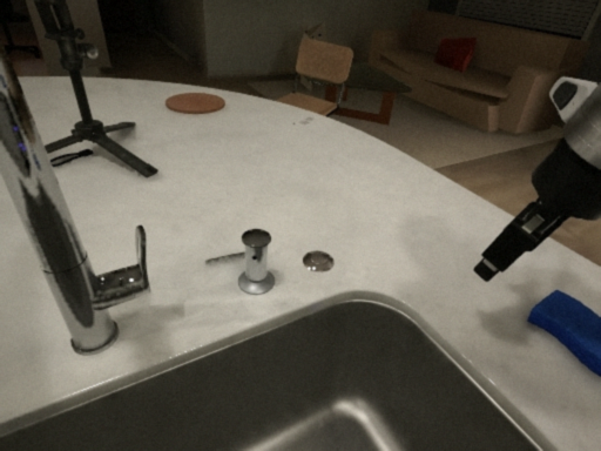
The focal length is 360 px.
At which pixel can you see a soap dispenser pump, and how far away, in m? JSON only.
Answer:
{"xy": [262, 288], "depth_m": 0.491}

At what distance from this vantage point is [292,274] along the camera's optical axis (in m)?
0.525

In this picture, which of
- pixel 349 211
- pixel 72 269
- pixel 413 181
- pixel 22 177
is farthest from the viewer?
pixel 413 181

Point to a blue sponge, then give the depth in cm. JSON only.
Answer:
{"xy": [573, 318], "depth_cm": 45.9}

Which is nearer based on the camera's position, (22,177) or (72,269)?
(22,177)

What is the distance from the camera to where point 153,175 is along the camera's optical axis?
28.68 inches

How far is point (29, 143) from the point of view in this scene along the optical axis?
0.275 metres

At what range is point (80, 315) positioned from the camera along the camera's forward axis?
0.368 meters

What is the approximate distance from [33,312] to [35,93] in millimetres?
930

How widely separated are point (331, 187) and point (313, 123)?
0.360m

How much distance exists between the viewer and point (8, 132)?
262 millimetres

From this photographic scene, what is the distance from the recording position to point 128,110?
101.1 cm

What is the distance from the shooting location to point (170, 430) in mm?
464

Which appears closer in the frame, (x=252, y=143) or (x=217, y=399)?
(x=217, y=399)

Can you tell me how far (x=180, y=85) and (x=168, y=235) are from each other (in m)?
0.858

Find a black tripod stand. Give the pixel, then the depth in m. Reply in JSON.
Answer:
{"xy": [74, 49], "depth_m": 0.660}

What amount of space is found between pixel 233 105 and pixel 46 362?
89.4 centimetres

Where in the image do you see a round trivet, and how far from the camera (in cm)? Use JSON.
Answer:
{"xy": [186, 100], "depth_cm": 108.5}

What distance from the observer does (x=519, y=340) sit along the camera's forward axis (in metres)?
0.457

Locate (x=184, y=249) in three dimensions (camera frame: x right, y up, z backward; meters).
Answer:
(-0.176, -0.037, -0.552)

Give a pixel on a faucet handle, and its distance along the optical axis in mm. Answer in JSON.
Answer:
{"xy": [134, 274], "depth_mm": 391}

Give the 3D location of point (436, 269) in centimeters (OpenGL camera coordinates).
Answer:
(20.8, -6.8, -55.6)
